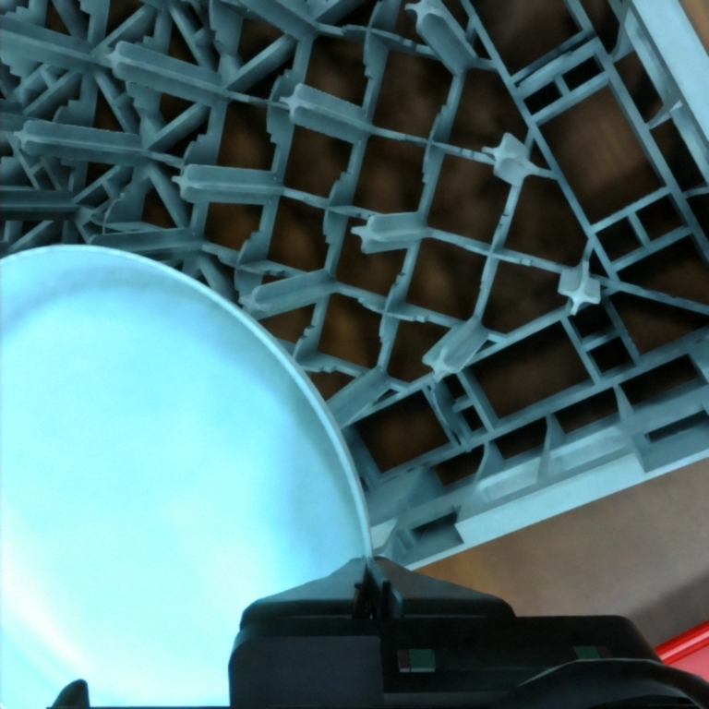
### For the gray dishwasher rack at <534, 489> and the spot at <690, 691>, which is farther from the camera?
gray dishwasher rack at <534, 489>

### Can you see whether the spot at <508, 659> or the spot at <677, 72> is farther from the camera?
spot at <677, 72>

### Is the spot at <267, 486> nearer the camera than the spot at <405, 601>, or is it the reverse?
spot at <405, 601>

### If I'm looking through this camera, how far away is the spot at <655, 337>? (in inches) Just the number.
12

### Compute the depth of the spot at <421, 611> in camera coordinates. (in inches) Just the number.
5

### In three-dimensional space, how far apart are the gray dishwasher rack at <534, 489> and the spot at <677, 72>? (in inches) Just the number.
5

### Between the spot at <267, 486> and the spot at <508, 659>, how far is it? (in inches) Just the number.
5

